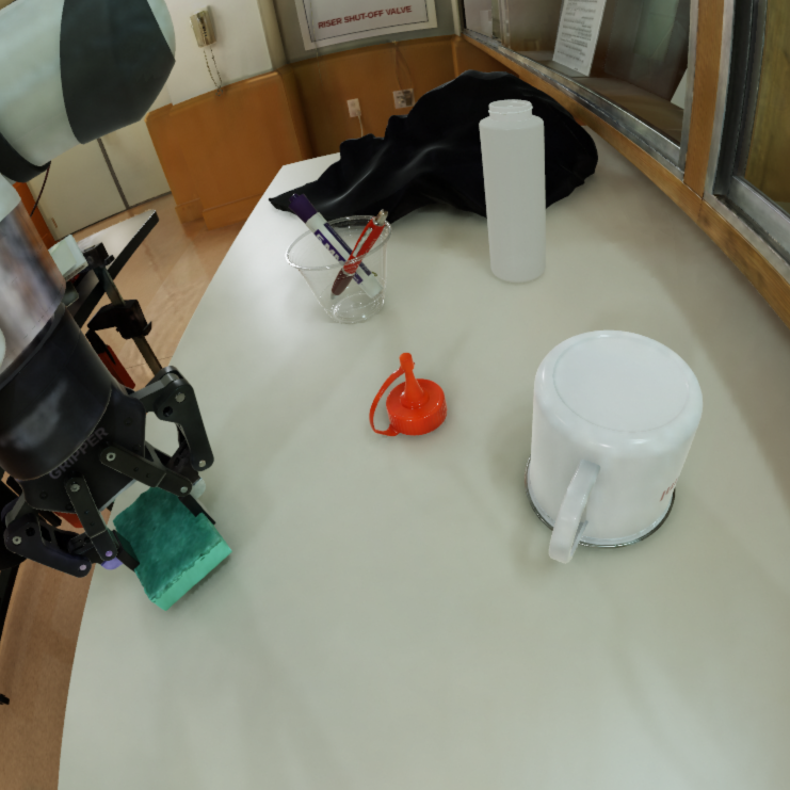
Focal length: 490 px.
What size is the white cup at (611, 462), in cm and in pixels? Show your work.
True size: about 12.3 cm
Edges: (602, 548), (625, 331)
Apparent size = sqrt((625 - 602)^2 + (548 - 331)^2) = 218 px
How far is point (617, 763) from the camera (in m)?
0.197
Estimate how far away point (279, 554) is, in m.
0.290
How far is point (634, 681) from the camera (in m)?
0.223
